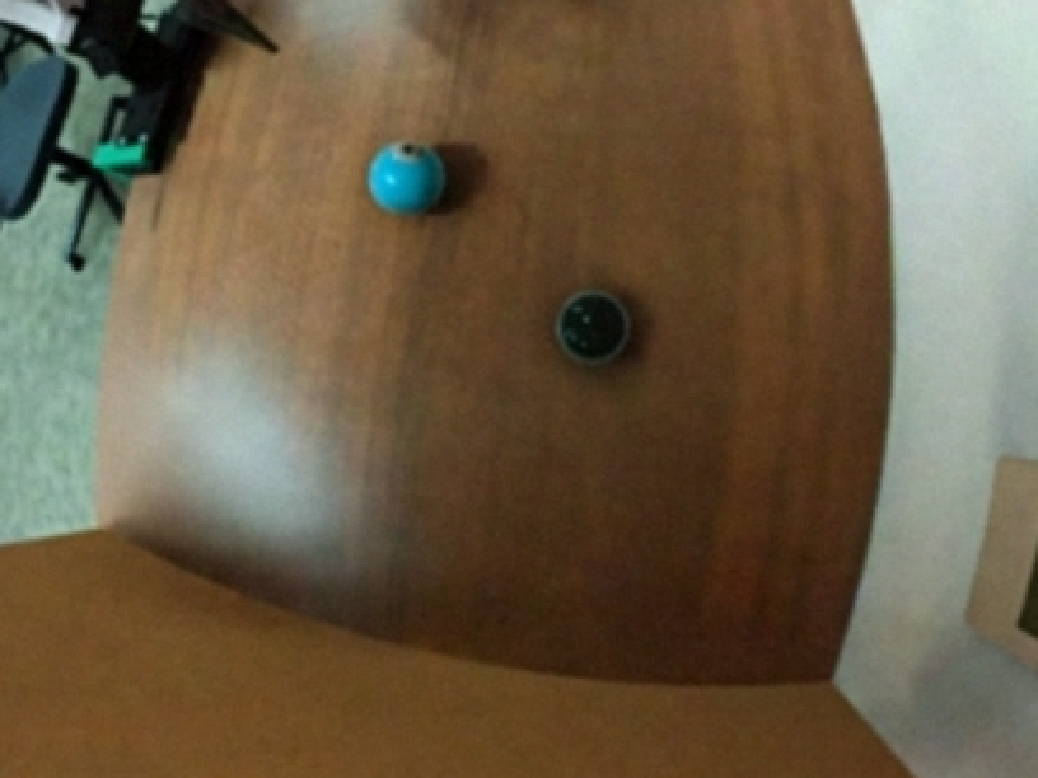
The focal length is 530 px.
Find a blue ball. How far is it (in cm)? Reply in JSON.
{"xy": [421, 171], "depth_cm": 38.8}
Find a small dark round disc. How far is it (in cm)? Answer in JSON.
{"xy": [604, 321], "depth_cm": 37.0}
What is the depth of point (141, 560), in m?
0.43
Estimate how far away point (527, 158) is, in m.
0.43
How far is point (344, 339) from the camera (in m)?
0.44
